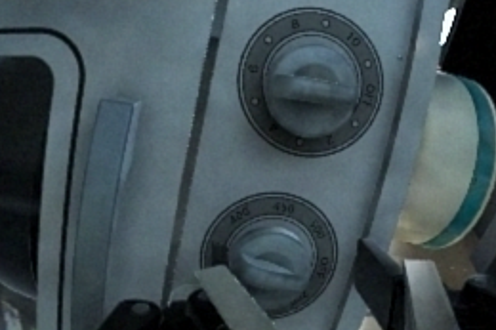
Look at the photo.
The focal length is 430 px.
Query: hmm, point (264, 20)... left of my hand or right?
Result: left
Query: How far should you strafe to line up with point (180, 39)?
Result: left: 4.4 centimeters
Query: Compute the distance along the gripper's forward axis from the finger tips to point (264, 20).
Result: 0.9 centimeters
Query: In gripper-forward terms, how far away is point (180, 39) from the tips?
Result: 0.6 centimeters
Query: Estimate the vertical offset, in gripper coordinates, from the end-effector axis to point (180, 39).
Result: up: 8.6 centimeters
